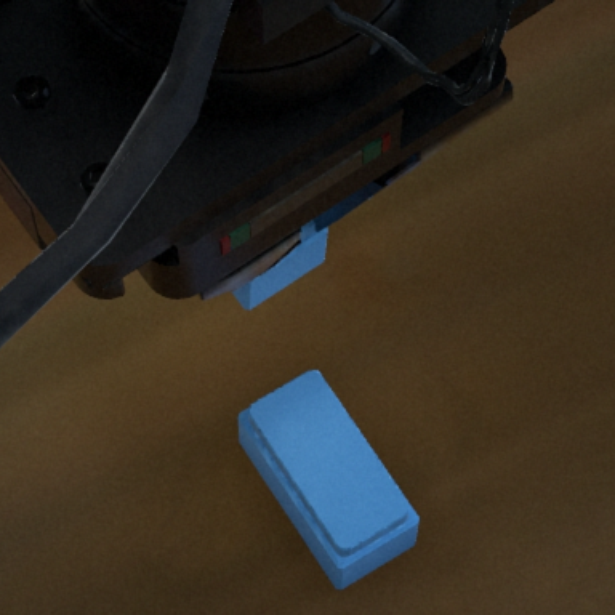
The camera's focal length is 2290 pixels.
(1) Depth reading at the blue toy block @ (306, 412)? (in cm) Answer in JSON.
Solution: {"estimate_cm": 47.3}
